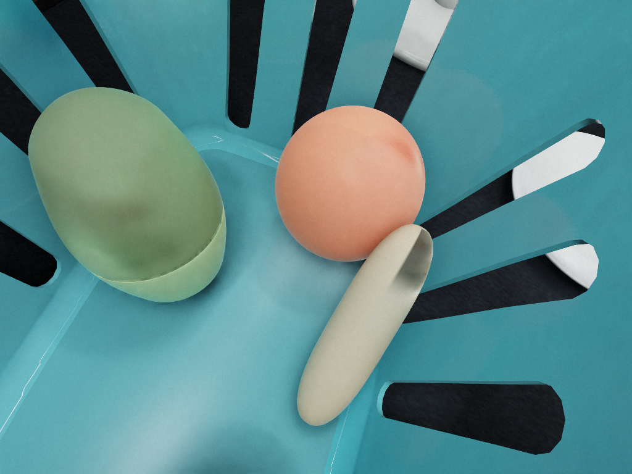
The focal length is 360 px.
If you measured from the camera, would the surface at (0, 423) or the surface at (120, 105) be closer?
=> the surface at (120, 105)
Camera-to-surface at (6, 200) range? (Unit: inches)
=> roughly 4.1 inches
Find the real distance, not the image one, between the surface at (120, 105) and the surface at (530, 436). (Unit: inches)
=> roughly 6.8 inches
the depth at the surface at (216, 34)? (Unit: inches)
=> roughly 5.3 inches
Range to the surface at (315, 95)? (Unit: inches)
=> roughly 7.7 inches
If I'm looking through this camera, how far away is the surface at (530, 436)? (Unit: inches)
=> roughly 5.3 inches
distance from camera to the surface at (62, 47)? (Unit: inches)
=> roughly 4.2 inches
